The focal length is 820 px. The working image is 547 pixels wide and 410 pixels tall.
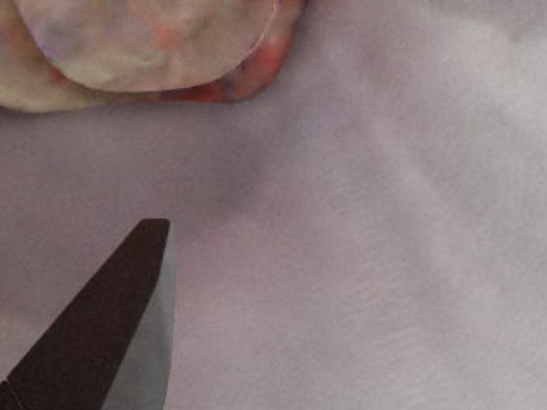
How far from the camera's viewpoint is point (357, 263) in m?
0.310

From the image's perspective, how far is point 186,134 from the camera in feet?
1.248

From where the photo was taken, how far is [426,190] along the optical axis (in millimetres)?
310

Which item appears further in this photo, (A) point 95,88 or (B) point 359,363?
(A) point 95,88

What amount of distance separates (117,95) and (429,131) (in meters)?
0.163

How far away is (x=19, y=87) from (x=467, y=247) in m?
0.216

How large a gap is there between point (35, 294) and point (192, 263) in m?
0.058

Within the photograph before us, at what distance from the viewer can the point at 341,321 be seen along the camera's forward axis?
0.288 m

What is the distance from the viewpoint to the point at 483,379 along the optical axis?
0.255 meters

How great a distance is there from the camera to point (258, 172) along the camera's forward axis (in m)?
0.360

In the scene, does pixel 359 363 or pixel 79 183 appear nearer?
pixel 359 363

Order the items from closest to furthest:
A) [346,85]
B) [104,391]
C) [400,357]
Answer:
[104,391] → [400,357] → [346,85]

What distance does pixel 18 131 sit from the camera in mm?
369

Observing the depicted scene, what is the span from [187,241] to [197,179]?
43 millimetres

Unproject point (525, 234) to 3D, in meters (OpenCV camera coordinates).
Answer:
(0.080, 0.009, 0.259)

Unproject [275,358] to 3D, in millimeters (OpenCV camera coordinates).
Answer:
(1, 51, 270)

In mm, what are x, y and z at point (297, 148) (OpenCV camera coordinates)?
(11, -26, 373)

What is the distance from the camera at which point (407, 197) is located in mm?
317

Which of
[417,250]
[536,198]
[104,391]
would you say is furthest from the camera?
[417,250]

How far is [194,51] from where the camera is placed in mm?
386

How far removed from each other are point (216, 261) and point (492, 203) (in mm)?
103

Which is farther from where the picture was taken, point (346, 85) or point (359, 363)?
point (346, 85)

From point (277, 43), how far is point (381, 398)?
8.53 inches
